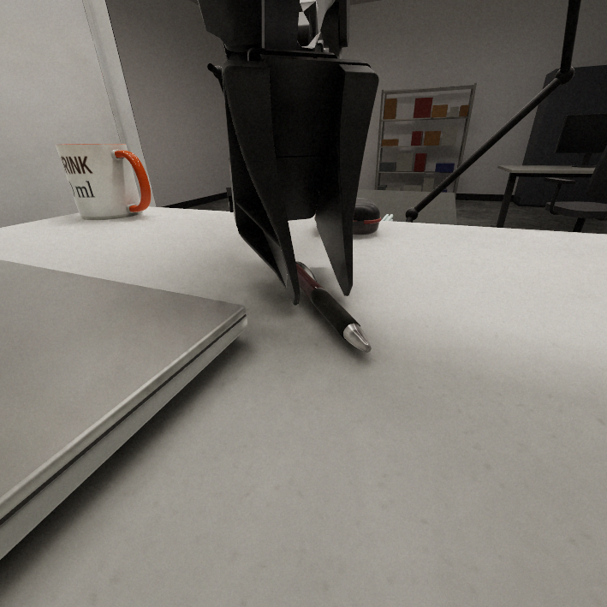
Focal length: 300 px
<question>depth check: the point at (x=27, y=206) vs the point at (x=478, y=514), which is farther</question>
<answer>The point at (x=27, y=206) is the farther one.</answer>
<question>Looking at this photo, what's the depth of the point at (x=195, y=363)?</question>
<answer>Close to 12.1 centimeters.</answer>
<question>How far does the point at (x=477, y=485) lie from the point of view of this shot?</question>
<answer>Roughly 8.8 centimeters from the viewpoint.</answer>
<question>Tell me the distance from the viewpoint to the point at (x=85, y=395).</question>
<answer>Estimated at 9.7 centimeters.</answer>
